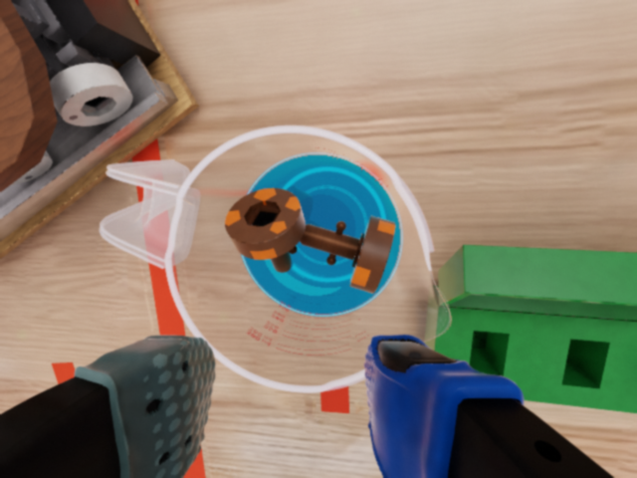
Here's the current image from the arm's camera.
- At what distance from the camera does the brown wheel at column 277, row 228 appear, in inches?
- approx. 5.2 in
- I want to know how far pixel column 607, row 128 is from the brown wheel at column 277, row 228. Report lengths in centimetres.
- approx. 16.4 cm
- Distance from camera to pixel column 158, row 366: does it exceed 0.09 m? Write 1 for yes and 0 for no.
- 0
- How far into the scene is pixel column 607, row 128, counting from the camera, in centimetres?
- approx. 15.7 cm
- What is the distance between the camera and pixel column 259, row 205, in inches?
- approx. 5.7 in
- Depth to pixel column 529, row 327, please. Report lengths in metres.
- approx. 0.153 m
